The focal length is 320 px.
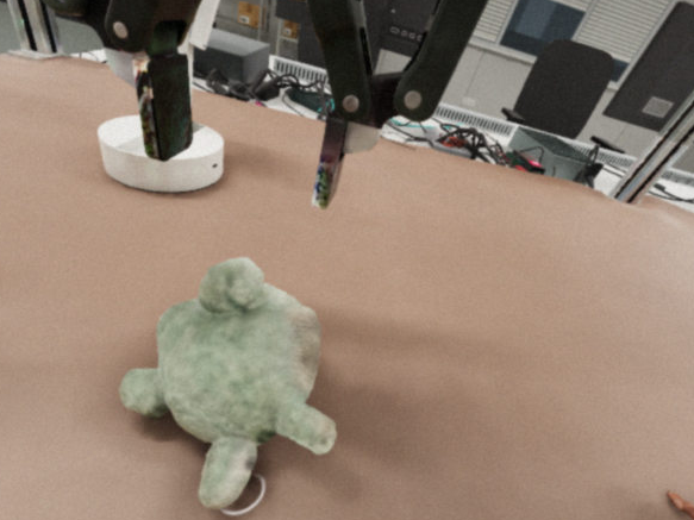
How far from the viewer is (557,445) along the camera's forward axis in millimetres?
224

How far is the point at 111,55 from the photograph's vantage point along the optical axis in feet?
0.36

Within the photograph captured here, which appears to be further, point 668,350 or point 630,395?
point 668,350

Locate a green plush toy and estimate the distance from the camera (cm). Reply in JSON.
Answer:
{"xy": [208, 370], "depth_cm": 15.4}

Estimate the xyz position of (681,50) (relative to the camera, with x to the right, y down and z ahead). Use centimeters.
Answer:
(109.4, -68.6, 99.4)

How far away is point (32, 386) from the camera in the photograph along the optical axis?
178 mm

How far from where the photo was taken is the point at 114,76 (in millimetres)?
555

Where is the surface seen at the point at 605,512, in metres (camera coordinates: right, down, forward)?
(0.154, 0.149, 0.198)

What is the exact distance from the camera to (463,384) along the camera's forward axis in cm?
24.3

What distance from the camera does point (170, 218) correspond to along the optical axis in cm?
30.7

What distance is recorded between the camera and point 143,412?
16.2cm

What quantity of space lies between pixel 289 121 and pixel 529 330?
1.690 feet

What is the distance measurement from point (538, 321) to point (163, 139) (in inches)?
13.50

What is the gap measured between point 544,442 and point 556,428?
0.02 m

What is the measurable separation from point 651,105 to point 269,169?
1435 millimetres

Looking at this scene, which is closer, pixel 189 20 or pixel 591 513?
pixel 189 20

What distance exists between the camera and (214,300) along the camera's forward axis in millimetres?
168
